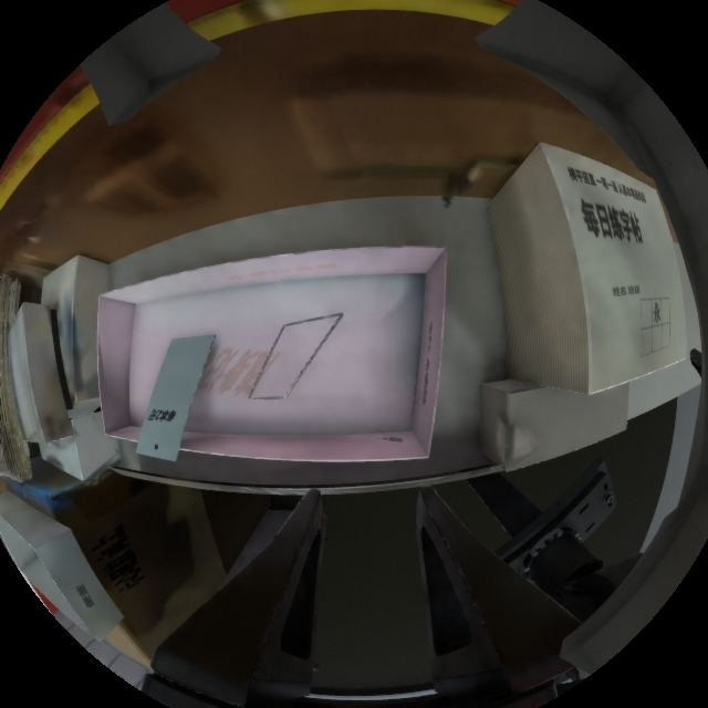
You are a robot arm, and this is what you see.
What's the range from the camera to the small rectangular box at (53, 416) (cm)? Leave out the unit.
17.3
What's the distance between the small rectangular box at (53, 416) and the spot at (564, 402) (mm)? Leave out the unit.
539
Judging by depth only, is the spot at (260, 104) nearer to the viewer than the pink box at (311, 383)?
yes
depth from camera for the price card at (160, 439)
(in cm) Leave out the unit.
21.5
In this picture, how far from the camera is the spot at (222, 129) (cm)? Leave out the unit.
13.3
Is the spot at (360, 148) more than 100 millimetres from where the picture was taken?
yes
